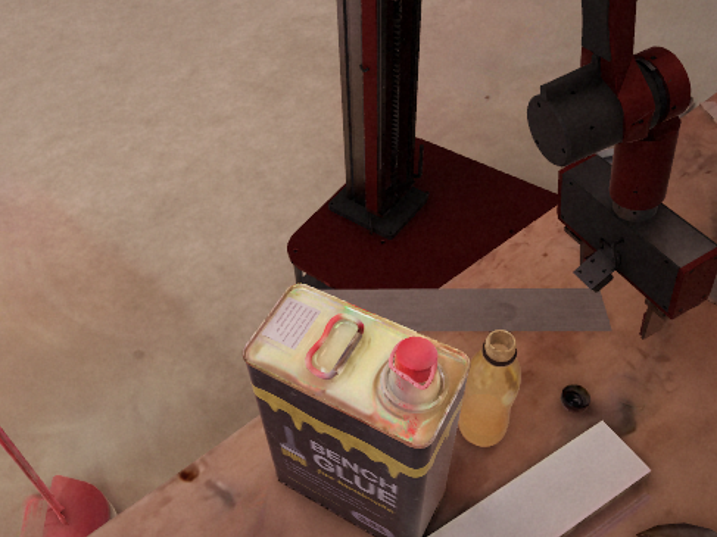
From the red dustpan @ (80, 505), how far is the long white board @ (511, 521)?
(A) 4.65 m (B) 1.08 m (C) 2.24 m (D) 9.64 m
B
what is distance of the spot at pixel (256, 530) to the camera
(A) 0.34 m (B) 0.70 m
B
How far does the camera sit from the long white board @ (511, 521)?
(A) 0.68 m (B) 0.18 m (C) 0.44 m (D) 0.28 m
A
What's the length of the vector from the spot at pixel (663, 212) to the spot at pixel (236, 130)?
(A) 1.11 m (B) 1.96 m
B
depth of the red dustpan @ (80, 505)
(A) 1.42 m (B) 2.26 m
A
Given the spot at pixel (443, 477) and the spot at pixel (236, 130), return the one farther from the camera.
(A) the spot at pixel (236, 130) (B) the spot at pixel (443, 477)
A
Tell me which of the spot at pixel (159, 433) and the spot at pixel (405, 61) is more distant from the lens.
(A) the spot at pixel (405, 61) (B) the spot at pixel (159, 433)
B
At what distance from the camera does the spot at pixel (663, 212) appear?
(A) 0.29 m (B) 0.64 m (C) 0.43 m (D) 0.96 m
B
